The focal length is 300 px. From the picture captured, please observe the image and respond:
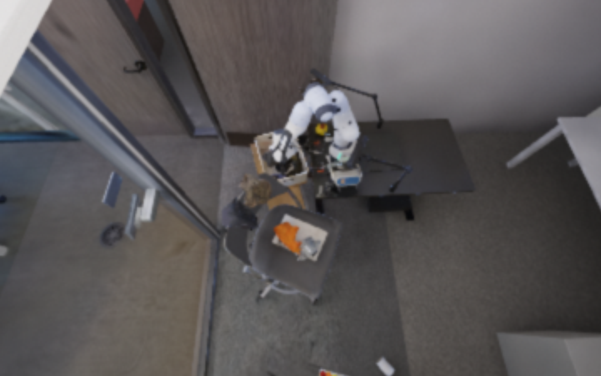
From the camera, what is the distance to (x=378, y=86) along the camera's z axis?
238.7 cm

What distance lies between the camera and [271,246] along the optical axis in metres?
1.87

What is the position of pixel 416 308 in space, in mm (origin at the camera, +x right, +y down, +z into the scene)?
(936, 961, 2449)

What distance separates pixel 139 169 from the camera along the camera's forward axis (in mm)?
1358

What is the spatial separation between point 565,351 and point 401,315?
99.1cm

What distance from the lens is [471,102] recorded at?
8.584 ft

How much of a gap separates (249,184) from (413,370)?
1912 mm

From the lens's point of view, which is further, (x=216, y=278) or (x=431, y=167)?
(x=216, y=278)

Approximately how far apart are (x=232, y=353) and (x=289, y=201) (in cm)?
126.9

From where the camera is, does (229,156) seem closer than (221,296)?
No

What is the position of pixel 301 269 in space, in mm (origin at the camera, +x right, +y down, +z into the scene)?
(3, 486, 1823)

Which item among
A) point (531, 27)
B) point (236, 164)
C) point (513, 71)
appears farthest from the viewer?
point (236, 164)

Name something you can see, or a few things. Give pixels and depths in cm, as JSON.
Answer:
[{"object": "grey chair", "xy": [308, 276], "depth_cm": 180.8}, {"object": "white rectangular board", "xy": [319, 236], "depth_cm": 188.4}, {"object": "orange cloth", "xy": [287, 236], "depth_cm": 183.9}]

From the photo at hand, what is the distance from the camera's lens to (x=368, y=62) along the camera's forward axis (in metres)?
2.15

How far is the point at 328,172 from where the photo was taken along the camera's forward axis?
204.9cm

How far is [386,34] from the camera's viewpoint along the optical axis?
1920mm

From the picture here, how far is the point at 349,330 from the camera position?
2.39 metres

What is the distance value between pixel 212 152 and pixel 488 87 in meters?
2.59
